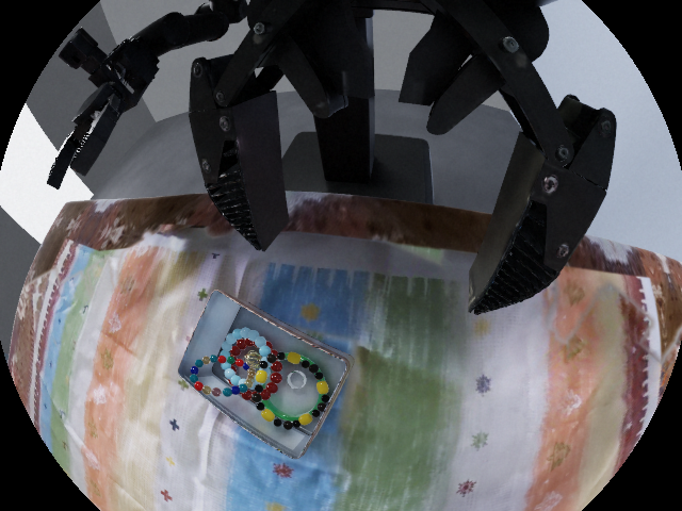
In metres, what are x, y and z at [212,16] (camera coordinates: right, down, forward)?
(-0.281, -0.524, 0.287)

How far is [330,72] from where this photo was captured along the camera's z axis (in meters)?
0.055

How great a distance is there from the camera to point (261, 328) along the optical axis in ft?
0.850

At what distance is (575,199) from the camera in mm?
41

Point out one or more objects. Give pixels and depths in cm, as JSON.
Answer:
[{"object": "light blue bead bracelet", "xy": [226, 365], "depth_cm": 22.9}, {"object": "dark red bead bracelet", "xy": [278, 365], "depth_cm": 22.3}, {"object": "multicolor bead bracelet", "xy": [250, 372], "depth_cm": 22.1}]

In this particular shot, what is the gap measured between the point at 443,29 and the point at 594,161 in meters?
0.049

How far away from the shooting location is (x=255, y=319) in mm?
264

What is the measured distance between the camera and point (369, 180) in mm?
735

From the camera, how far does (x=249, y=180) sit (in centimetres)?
8.4

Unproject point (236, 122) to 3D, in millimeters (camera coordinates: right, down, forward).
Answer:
(-34, -43, 65)

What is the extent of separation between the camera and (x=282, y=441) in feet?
0.567

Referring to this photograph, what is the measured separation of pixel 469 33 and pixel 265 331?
28.6cm

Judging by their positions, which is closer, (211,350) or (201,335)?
(201,335)

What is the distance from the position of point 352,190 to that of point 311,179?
14.7 cm

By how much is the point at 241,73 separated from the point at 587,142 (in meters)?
0.093

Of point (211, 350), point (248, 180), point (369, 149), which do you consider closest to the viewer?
point (248, 180)

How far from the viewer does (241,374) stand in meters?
0.241

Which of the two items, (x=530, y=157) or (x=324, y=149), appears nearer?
(x=530, y=157)
